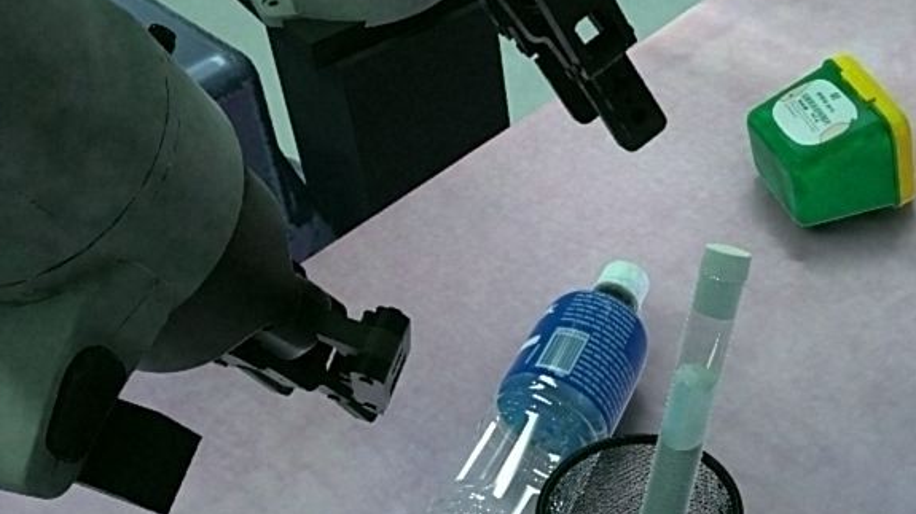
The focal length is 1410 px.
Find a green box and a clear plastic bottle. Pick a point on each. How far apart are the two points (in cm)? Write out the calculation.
Green box: pixel (840, 151), depth ≈ 83.3 cm
Clear plastic bottle: pixel (551, 401), depth ≈ 70.1 cm
Gap across the image ≈ 22.1 cm
Depth gap = 83.3 - 70.1 = 13.2 cm
Distance = sqrt(gap across the image^2 + depth gap^2) = sqrt(22.1^2 + 13.2^2) = 25.7 cm
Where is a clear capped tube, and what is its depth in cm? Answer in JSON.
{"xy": [714, 306], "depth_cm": 59.1}
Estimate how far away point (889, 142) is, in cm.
83.4
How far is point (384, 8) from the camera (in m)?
1.057
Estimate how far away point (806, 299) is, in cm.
82.6
